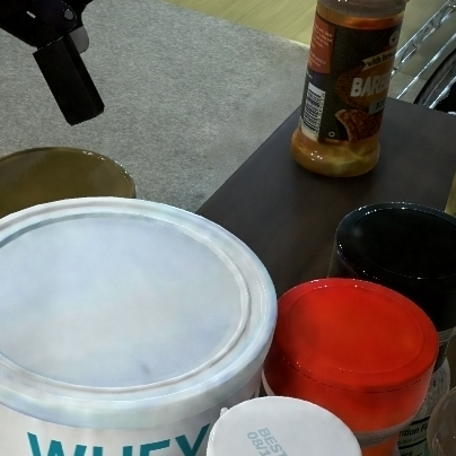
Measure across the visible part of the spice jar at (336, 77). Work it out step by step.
Physical size ≈ 4.9 cm
Opposite edges: (305, 73), (389, 86)
Apparent size = √((389 − 305)² + (86 − 73)²) = 85 px
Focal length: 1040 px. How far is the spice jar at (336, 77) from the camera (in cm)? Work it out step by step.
Depth = focal length × physical size / apparent size = 1040 × 4.9 / 85 = 60.0 cm
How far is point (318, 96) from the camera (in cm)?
61.3
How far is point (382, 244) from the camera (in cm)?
35.8
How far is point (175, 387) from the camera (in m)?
0.287
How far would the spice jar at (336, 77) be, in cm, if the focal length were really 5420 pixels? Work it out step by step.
Depth = focal length × physical size / apparent size = 5420 × 4.9 / 85 = 312.4 cm
